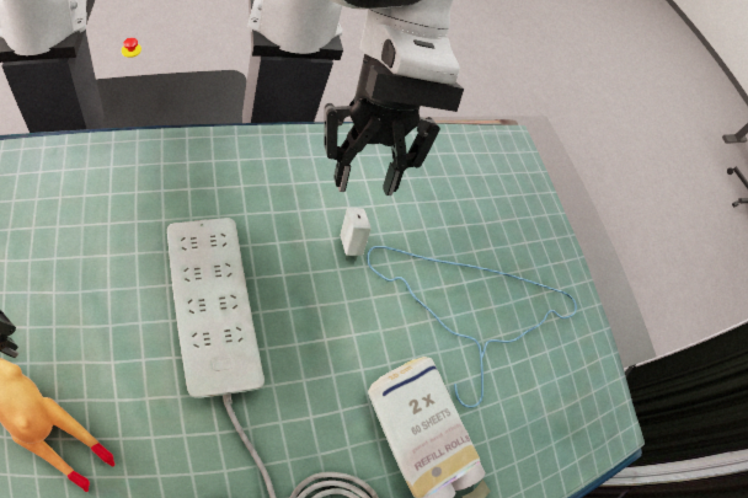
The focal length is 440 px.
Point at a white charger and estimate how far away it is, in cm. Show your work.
Location: (358, 240)
Edges: (349, 255), (361, 209)
Apparent size = sqrt((361 - 349)^2 + (255 - 209)^2) = 48 px
Physical size ≈ 6.5 cm
Distance = focal length * physical size / apparent size = 440 * 6.5 / 48 = 59.6 cm
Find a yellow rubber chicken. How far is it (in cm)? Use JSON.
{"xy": [33, 411], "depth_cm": 36.8}
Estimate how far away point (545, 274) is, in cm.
67.7
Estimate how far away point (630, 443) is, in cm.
53.6
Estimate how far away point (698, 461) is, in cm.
52.3
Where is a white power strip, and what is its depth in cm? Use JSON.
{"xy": [209, 354], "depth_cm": 47.7}
